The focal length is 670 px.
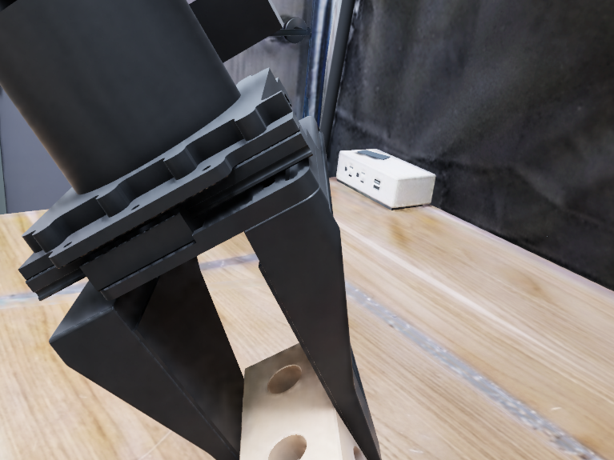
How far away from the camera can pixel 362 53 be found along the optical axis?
1112mm

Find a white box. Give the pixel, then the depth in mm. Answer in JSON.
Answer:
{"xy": [418, 184], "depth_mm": 919}

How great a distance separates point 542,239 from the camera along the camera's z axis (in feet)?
2.735

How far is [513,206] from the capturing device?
0.868m

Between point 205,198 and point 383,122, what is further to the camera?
point 383,122

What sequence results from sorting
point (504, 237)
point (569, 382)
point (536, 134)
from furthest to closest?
point (504, 237) → point (536, 134) → point (569, 382)

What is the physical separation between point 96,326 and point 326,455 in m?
0.065

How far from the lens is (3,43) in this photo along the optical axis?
0.539 feet

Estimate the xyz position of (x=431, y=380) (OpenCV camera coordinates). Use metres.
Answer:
(0.101, 0.122, 0.542)

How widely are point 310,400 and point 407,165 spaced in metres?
0.804

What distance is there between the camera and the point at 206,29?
0.258m

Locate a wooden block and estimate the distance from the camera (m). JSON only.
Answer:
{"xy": [278, 426], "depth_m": 0.180}

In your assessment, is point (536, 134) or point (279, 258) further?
point (536, 134)

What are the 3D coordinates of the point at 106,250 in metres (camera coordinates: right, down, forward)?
(-0.049, 0.005, 0.161)

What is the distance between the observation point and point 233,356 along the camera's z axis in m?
0.213

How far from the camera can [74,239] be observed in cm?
16.3

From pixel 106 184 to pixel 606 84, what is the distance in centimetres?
68.9

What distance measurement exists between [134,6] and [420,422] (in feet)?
1.311

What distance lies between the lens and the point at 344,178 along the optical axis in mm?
996
